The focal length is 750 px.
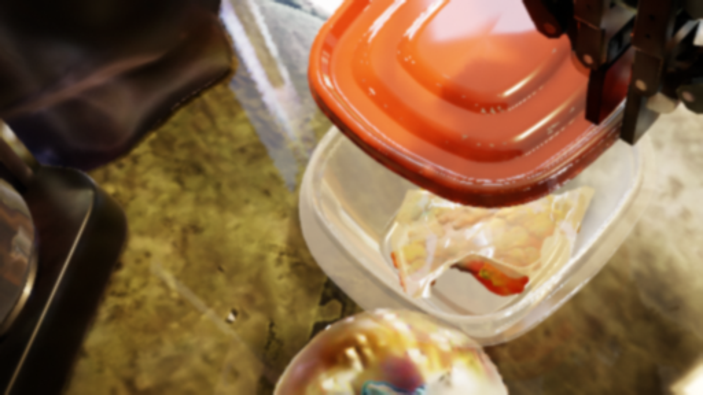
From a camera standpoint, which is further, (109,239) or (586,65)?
(109,239)

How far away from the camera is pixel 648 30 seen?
0.25m

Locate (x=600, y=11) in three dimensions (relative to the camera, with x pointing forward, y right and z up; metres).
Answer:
(0.262, 0.088, 0.065)

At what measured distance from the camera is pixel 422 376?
1.331ft

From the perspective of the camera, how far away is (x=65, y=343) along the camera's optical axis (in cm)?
46.2

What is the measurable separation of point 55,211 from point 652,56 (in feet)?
1.23

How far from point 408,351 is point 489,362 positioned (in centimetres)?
5.5

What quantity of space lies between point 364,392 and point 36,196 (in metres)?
0.25

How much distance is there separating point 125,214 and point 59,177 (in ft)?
0.16

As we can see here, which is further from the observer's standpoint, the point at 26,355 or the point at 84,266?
the point at 84,266

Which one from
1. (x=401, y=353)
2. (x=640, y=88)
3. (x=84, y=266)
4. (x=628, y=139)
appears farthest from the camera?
(x=84, y=266)

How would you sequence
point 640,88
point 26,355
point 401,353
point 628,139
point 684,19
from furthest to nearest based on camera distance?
point 26,355 → point 401,353 → point 628,139 → point 640,88 → point 684,19

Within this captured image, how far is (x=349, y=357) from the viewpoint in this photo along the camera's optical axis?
0.40 metres

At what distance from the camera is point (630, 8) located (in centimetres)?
26.0

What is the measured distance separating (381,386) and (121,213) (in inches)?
8.74

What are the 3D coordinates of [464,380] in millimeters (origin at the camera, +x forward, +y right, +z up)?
(390, 59, -96)

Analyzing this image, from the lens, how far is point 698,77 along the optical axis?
0.26 meters

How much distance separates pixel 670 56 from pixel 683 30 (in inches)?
0.73

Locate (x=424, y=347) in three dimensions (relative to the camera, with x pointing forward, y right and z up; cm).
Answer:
(39.8, 3.9, -8.0)

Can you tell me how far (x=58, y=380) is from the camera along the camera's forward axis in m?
0.46

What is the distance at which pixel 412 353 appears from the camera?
40.3cm

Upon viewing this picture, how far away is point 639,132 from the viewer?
12.34 inches

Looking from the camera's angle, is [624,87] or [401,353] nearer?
[624,87]
